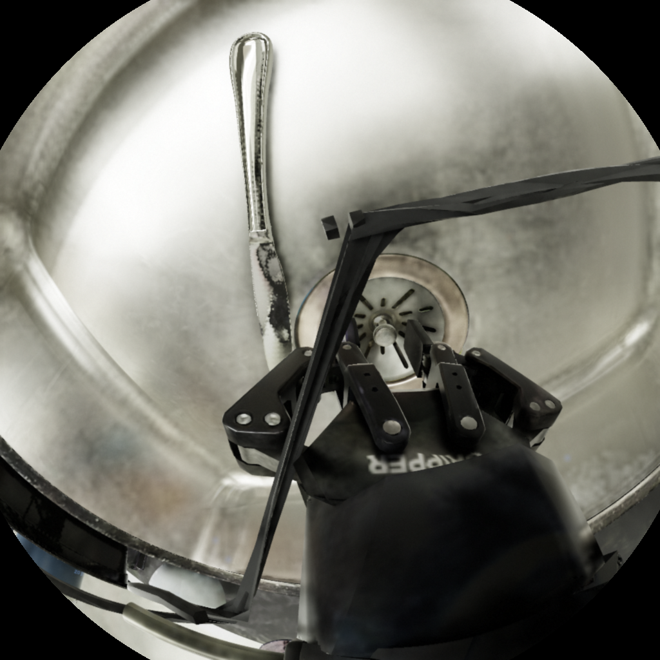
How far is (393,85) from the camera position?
0.259 feet

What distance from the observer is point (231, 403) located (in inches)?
7.94

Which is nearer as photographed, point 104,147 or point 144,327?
point 104,147

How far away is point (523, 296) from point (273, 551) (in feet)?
1.033

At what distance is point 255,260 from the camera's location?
0.129 meters

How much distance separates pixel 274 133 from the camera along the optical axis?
96 mm

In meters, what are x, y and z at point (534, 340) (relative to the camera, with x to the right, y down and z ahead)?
(0.154, 0.008, 0.153)

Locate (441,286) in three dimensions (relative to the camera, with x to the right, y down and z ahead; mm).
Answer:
(66, -26, 143)

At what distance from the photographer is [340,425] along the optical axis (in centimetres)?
8.1

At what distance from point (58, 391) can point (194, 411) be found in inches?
5.52

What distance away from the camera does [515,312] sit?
0.469ft

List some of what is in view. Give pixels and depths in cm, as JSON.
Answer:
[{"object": "knife", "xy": [250, 82], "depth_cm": 7.4}]

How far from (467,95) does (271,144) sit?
101 millimetres

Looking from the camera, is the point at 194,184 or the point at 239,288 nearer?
the point at 194,184

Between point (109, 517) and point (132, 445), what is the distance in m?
0.082

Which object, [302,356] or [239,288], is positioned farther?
[239,288]

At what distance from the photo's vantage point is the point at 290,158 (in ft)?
0.341

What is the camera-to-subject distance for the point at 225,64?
71mm
